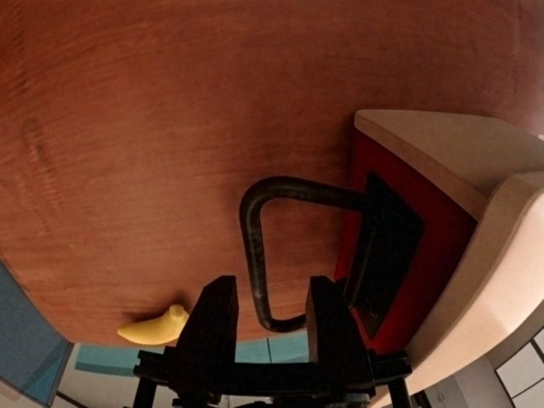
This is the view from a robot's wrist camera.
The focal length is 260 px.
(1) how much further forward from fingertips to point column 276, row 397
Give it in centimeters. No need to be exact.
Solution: 2
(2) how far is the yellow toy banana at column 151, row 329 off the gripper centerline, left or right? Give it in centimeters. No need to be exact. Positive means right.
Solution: -10
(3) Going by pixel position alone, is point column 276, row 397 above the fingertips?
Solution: no
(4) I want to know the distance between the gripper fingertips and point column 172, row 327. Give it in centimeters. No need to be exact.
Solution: 11
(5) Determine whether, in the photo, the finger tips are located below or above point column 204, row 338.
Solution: above
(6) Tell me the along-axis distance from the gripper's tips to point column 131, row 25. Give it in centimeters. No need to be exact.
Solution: 4
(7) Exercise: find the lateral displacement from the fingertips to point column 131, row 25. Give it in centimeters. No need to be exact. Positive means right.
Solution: -6
